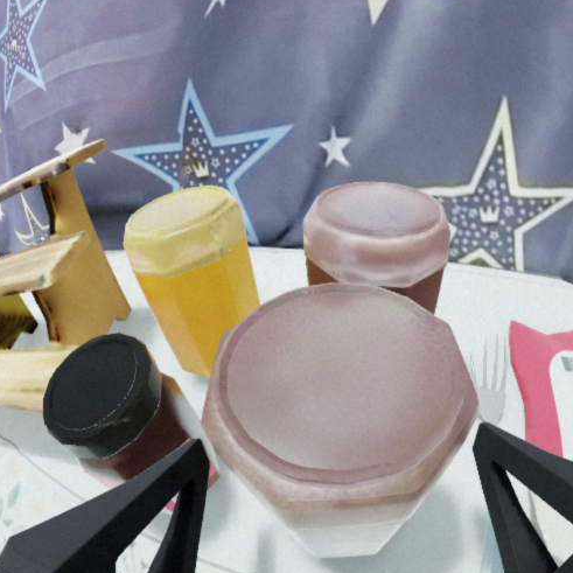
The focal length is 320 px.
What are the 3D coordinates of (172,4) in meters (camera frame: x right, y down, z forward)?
(-0.112, -0.254, 0.204)

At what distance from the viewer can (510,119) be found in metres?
0.196

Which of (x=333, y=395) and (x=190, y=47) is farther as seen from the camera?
(x=190, y=47)

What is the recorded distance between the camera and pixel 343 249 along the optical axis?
0.127 m

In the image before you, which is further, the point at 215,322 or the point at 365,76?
the point at 365,76

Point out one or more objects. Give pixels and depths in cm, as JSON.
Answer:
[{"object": "wooden tiered shelf", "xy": [74, 313], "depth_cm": 20.4}]

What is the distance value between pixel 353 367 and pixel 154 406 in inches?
3.19

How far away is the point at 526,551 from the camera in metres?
0.054

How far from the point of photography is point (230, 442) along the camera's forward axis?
62 mm

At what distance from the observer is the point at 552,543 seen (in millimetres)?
75

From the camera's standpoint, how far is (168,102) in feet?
0.919

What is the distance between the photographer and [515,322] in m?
0.203

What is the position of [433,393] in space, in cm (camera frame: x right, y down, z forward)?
(3.2, 2.3, 6.2)

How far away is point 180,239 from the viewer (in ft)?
0.494

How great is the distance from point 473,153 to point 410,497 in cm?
27.2

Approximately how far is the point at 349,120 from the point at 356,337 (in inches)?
8.87

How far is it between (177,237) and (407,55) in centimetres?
21.0

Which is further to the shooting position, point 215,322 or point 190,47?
point 190,47
